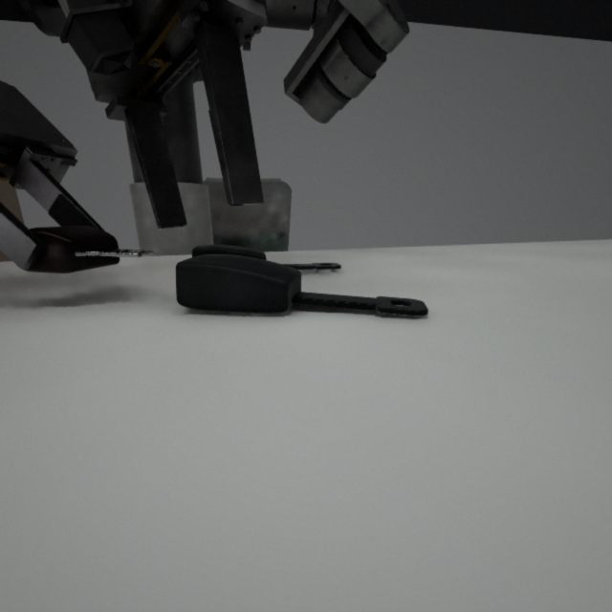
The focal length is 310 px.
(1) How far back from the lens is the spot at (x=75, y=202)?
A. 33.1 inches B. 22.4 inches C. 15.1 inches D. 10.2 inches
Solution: D
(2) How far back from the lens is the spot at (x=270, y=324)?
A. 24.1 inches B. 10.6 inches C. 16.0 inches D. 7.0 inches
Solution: D
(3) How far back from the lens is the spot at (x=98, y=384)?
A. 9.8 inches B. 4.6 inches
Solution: B
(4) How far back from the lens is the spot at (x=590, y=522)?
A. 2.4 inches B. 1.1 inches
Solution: A
